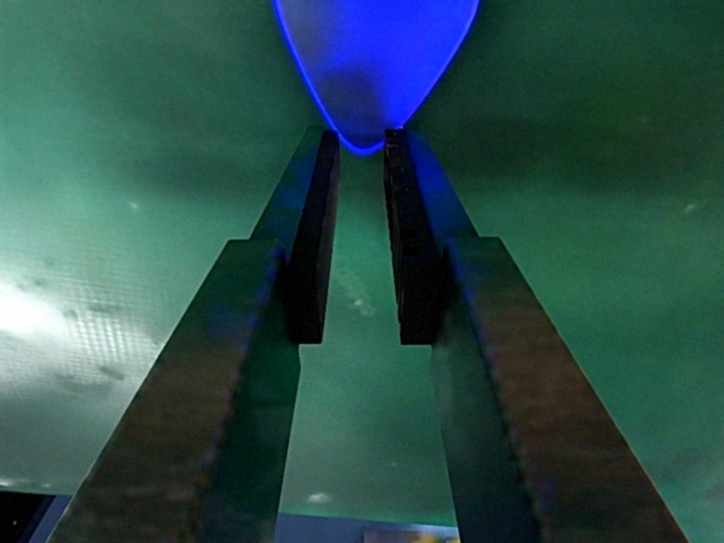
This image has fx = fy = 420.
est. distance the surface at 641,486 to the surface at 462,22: 8cm.
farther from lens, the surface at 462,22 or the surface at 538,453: The surface at 462,22.
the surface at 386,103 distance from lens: 9cm.
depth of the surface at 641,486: 2cm.
